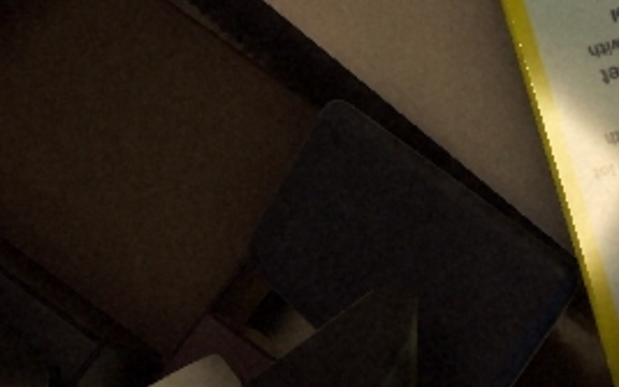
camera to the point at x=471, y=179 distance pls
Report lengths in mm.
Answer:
Approx. 141 millimetres.
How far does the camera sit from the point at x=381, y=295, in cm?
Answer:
Approx. 10.4 centimetres.
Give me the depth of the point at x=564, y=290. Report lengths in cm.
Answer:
Approx. 11.3 centimetres.
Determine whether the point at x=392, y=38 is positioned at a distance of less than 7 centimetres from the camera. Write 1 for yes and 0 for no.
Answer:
0
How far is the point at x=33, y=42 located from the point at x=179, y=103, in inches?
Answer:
Approx. 0.9 inches.
